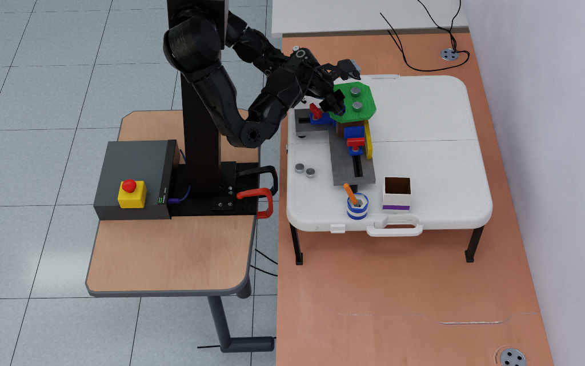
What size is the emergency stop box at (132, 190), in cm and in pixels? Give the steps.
Actual span ≈ 8.1 cm
Edge pixels: (130, 208), (134, 180)
Span in pixels = √((134 − 130)² + (208 − 180)²) = 28 px
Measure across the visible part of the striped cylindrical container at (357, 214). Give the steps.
Actual span ≈ 6.8 cm
Edge pixels: (356, 220), (358, 192)
Span in pixels = √((358 − 356)² + (220 − 192)²) = 28 px
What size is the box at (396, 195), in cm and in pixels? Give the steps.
Actual span ≈ 9.1 cm
Edge pixels: (396, 176), (396, 212)
Span in pixels = 212 − 176 = 36 px
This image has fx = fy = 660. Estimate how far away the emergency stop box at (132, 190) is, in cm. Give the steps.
Distance = focal length × actual span ÷ span in pixels = 660 × 8.1 ÷ 28 = 190.9 cm
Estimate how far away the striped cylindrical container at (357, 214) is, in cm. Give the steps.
Distance = focal length × actual span ÷ span in pixels = 660 × 6.8 ÷ 28 = 160.3 cm
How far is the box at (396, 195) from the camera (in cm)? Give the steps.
Distance = focal length × actual span ÷ span in pixels = 660 × 9.1 ÷ 36 = 166.8 cm
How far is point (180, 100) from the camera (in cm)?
330.1
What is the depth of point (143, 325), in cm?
254.8
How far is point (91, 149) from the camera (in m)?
3.12
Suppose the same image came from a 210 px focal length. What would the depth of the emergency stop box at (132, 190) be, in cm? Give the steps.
Distance = focal length × actual span ÷ span in pixels = 210 × 8.1 ÷ 28 = 60.8 cm
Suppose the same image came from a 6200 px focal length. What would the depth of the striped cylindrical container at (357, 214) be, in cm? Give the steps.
Distance = focal length × actual span ÷ span in pixels = 6200 × 6.8 ÷ 28 = 1505.7 cm
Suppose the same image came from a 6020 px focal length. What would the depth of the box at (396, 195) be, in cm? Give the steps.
Distance = focal length × actual span ÷ span in pixels = 6020 × 9.1 ÷ 36 = 1521.7 cm
